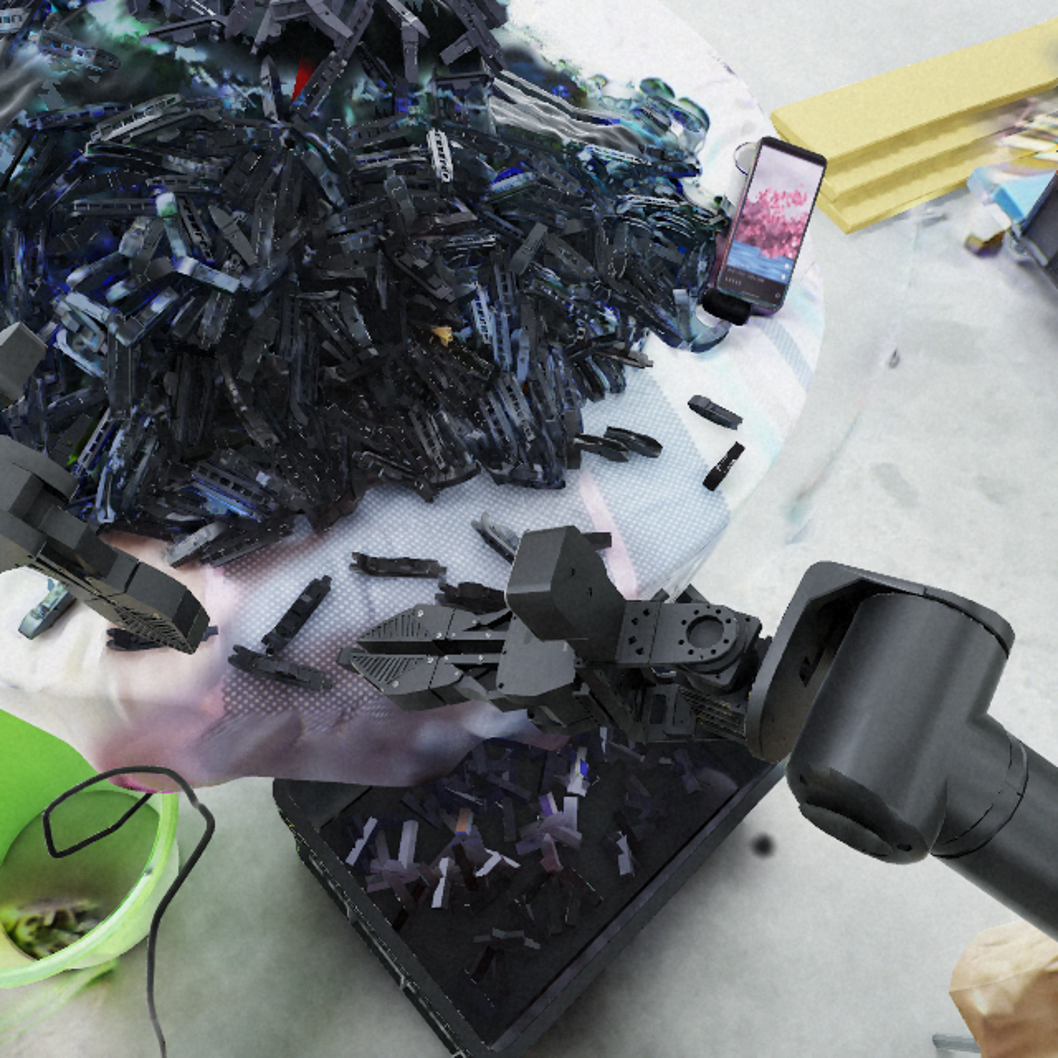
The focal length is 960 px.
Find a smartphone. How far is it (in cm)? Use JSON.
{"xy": [741, 270], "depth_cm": 95.5}
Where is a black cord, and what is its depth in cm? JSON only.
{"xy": [179, 881], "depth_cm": 62.8}
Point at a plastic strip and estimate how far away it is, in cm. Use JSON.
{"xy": [215, 498], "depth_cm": 74.1}
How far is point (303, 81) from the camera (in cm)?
76.6
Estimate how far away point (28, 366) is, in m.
0.59
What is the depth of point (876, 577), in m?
0.50
